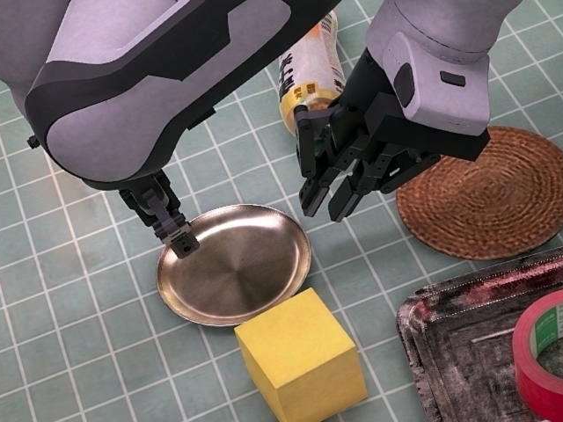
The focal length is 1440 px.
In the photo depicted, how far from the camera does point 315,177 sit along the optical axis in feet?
3.86

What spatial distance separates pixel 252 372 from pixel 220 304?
0.342 feet

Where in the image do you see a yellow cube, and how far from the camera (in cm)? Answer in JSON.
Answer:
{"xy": [312, 363], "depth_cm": 108.4}

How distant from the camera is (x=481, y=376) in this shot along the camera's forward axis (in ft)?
3.71

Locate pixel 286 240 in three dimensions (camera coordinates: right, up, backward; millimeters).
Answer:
(4, -26, -1263)

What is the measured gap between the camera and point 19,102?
41.06 inches

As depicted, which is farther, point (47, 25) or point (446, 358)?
point (446, 358)

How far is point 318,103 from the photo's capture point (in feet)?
4.24

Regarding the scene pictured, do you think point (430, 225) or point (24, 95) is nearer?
point (24, 95)

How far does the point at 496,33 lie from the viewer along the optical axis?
1068mm

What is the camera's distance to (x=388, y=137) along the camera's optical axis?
105.7 centimetres

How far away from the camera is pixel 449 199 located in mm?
1258

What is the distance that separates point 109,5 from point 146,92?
0.09 meters

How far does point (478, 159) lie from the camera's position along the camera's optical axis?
4.210 feet

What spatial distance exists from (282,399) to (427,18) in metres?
0.30

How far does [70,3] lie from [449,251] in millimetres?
419

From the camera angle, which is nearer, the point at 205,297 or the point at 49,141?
the point at 49,141

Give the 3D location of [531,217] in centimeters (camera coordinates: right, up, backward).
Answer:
(21.3, -0.6, -122.8)
